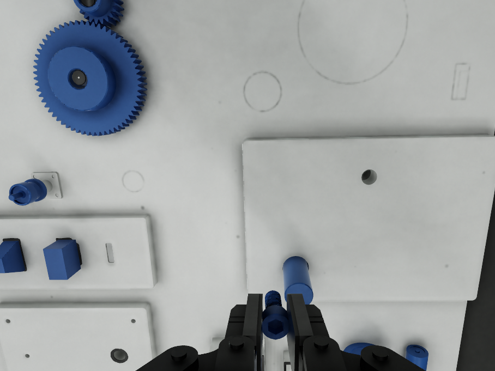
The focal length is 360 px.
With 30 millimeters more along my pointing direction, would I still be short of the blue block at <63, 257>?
yes
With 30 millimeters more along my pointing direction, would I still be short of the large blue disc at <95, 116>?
yes
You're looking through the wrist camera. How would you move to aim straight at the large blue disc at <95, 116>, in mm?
left: 105 millimeters and up: 90 millimeters
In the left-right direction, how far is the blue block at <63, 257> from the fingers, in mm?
left: 129 millimeters
